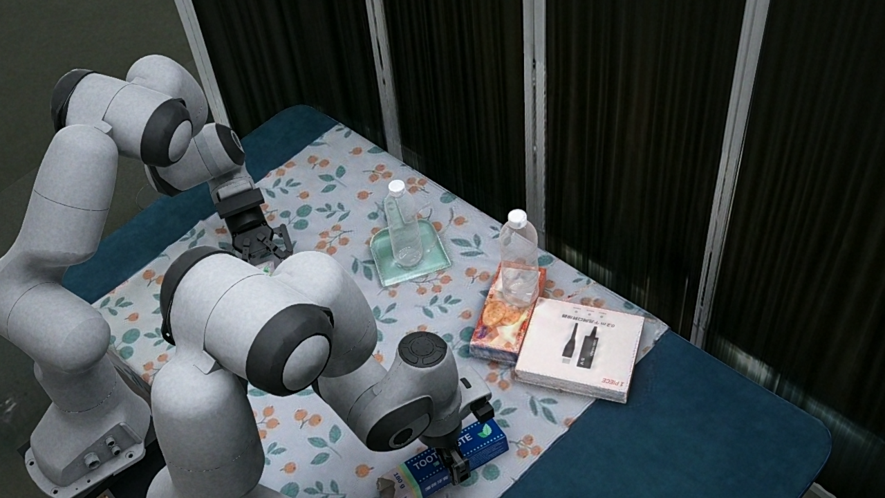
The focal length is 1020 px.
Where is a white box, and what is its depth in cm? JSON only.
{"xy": [590, 367], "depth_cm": 177.8}
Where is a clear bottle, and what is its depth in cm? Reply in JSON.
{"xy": [402, 220], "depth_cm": 188.7}
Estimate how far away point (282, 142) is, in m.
2.270
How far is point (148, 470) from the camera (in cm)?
183.7
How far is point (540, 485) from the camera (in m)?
1.683
